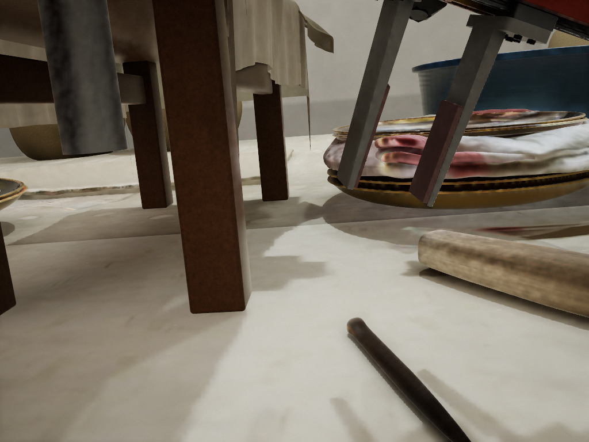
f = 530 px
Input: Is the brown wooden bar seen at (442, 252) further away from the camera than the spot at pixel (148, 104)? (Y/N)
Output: N
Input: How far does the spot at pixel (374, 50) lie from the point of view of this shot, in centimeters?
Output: Somewhere near 26.4 centimeters.
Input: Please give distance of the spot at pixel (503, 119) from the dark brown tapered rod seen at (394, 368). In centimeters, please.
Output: Roughly 66.6 centimeters.
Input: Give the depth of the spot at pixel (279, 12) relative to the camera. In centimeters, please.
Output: 56.1 centimeters.
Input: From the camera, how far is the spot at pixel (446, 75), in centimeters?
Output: The depth is 99.8 centimeters.
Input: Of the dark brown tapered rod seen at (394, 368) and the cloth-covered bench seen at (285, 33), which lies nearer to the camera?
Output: The dark brown tapered rod, I think.
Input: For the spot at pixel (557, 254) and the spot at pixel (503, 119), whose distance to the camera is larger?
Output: It would be the spot at pixel (503, 119).
